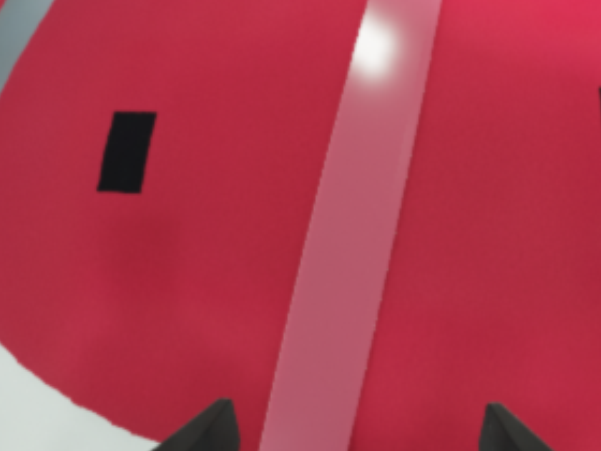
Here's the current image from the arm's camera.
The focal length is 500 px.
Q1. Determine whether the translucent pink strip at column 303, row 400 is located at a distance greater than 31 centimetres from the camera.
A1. no

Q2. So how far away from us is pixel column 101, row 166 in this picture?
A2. roughly 23.0 centimetres

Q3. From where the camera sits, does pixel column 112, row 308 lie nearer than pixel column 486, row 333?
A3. no

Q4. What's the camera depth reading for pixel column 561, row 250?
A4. roughly 18.7 centimetres

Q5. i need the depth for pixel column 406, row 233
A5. roughly 19.9 centimetres

